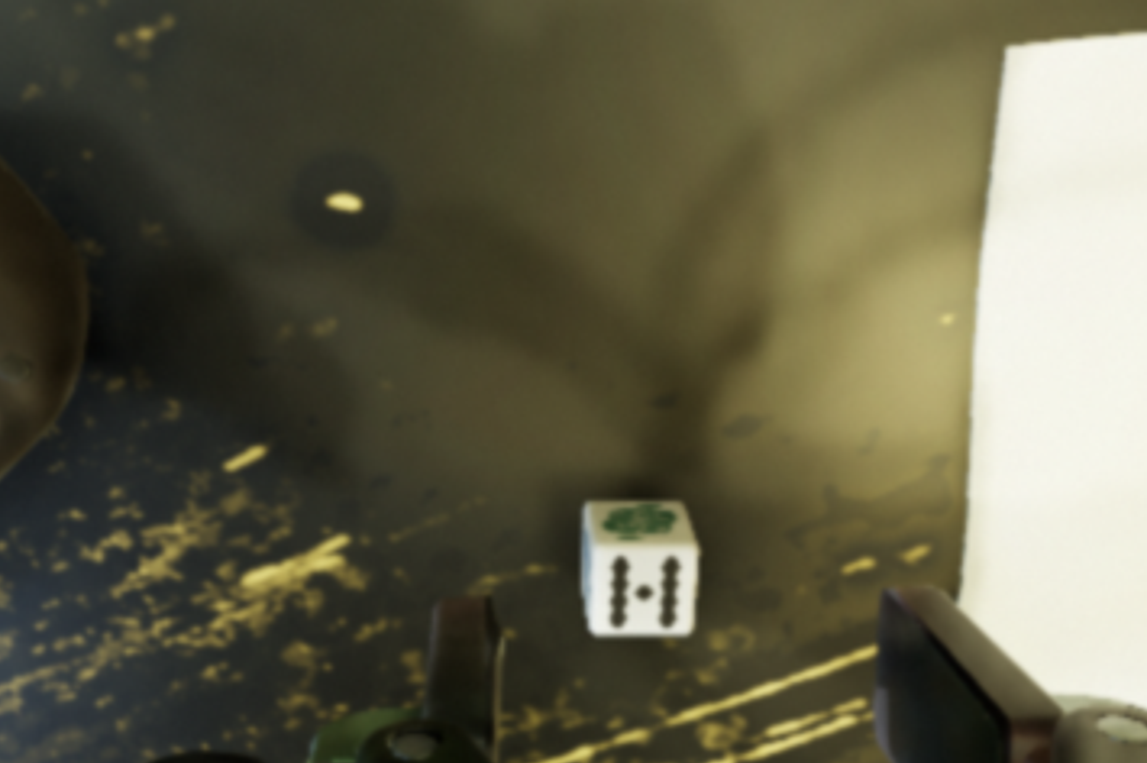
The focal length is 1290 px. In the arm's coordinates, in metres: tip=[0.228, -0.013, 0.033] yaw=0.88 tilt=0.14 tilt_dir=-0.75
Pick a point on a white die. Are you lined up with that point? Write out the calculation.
White die: at (628, 557)
Going straight down, the gripper lands at: (650, 557)
Gap right in the picture ≈ -0.004 m
Gap up in the picture ≈ 0.000 m
Picture right, in the arm's axes = (cos(yaw), sin(yaw)) = (cos(0.88), sin(0.88)) = (0.637, 0.771)
Picture up, in the arm's axes = (-sin(yaw), cos(yaw)) = (-0.771, 0.637)
Move = gap right * picture right + gap up * picture up = -0.004 * (0.637, 0.771) + 0.000 * (-0.771, 0.637) = (-0.003, -0.003) m
Goal = tip + move = (0.228, -0.013) + (-0.003, -0.003) = (0.225, -0.016) m
Length of the move = sqrt((-0.003)^2 + (-0.003)^2) = 0.004 m
Lined up (within 0.02 m)? 0.004 < 0.02, so yes
